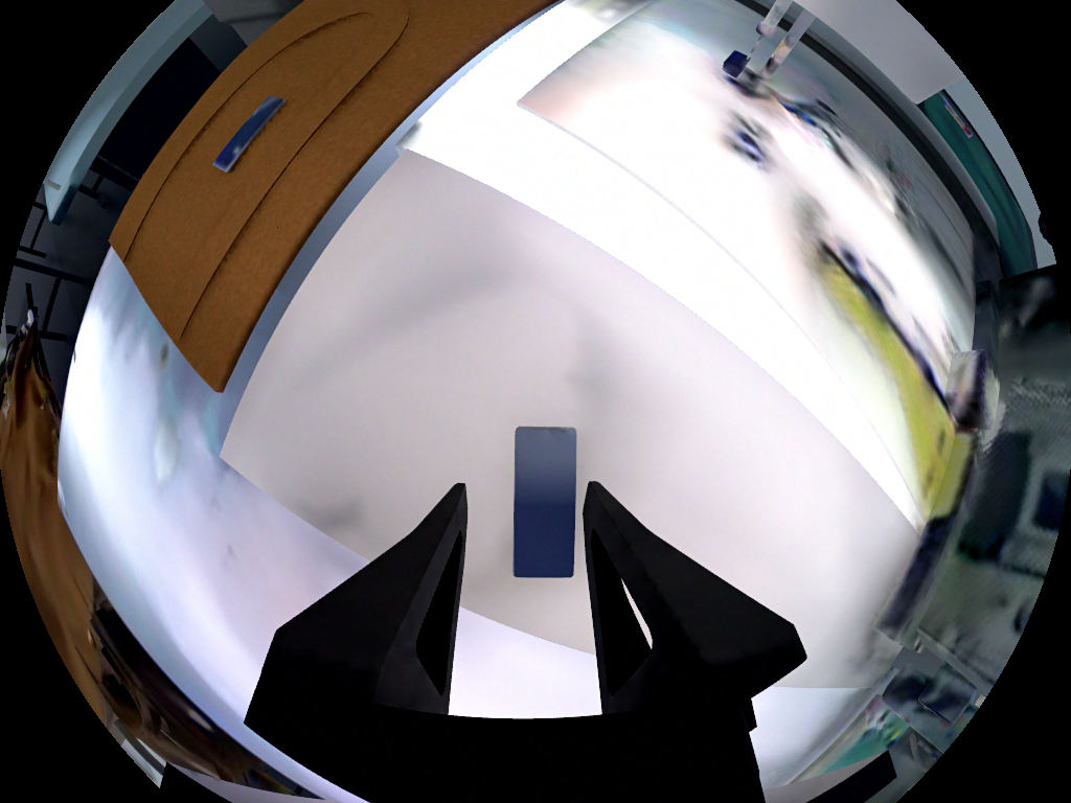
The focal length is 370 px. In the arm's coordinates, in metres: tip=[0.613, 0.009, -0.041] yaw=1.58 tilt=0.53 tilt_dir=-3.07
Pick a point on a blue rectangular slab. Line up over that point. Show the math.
Blue rectangular slab: at (543, 511)
Going straight down, the gripper lands at: (526, 485)
Offset right in the image ≈ 0.007 m
Offset up in the image ≈ -0.010 m
Image right, in the arm's axes = (cos(yaw), sin(yaw)) = (cos(1.58), sin(1.58)) = (-0.009, 1.000)
Image up, in the arm's axes = (-sin(yaw), cos(yaw)) = (-1.000, -0.009)
Move = offset right · image right + offset up · image up = 0.007 · (-0.009, 1.000) + (-0.010) · (-1.000, -0.009) = (0.010, 0.007) m
New position = tip + move = (0.613, 0.009) + (0.010, 0.007) = (0.623, 0.016) m
Distance to move = √(0.010² + 0.007²) = 0.012 m
Lined up before the move (within 0.02 m)? 0.012 < 0.02, so yes
